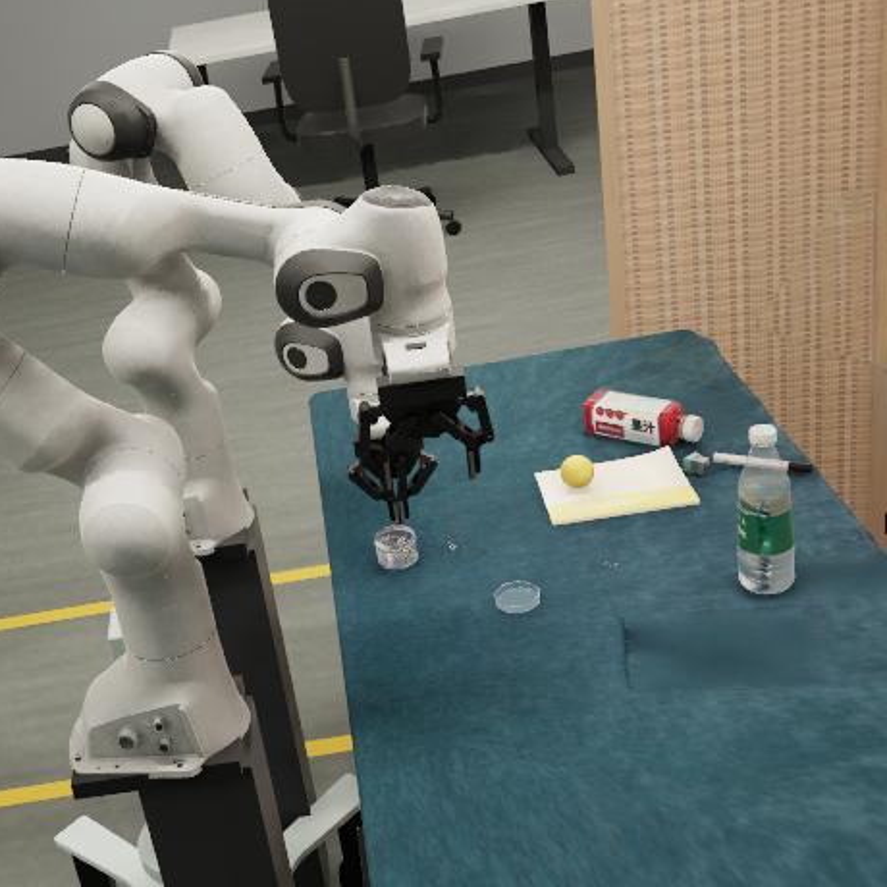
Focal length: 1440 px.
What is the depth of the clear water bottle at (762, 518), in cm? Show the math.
Real span ≈ 6.3 cm
Endpoints: (739, 518), (792, 518)
Apparent span = 792 − 739 = 53 px
Depth = focal length × real span / apparent span = 1440 × 6.3 / 53 = 171.2 cm
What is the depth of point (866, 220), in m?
2.525
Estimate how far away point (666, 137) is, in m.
2.529
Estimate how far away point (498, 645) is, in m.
1.835
